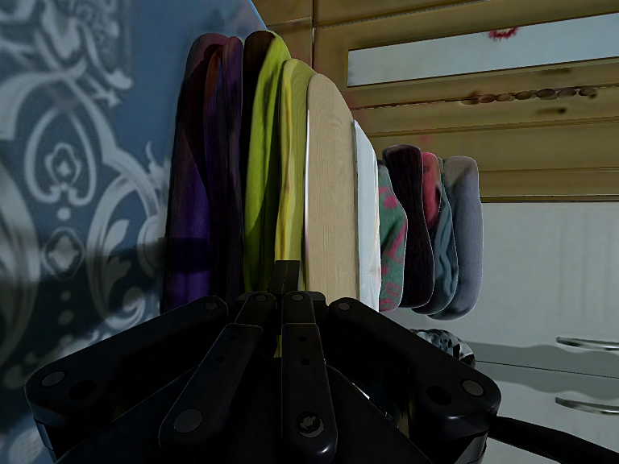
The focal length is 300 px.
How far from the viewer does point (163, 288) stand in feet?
0.746

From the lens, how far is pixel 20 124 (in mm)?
136

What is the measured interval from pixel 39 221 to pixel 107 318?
0.229ft

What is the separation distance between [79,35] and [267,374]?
0.653 feet

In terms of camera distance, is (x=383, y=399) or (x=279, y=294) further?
(x=279, y=294)

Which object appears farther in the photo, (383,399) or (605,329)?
(605,329)

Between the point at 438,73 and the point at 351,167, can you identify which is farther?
the point at 438,73

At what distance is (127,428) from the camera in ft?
0.223

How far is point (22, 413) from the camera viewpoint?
14.1 centimetres

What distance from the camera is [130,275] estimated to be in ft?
0.651

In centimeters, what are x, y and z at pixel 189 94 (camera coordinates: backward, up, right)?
(-23.0, 10.6, -9.3)

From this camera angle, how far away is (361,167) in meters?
0.322

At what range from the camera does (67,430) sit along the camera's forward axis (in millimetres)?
73

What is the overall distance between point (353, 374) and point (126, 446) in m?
0.073

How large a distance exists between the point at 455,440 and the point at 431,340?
25.74 inches

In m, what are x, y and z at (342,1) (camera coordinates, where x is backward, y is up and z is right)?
(-0.975, 0.758, 0.107)

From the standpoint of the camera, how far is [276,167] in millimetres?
219

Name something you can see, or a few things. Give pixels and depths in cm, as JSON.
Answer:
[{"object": "yellow folded shirt", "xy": [305, 142], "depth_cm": 22.8}, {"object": "white folded shirt", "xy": [367, 296], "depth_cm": 31.1}]
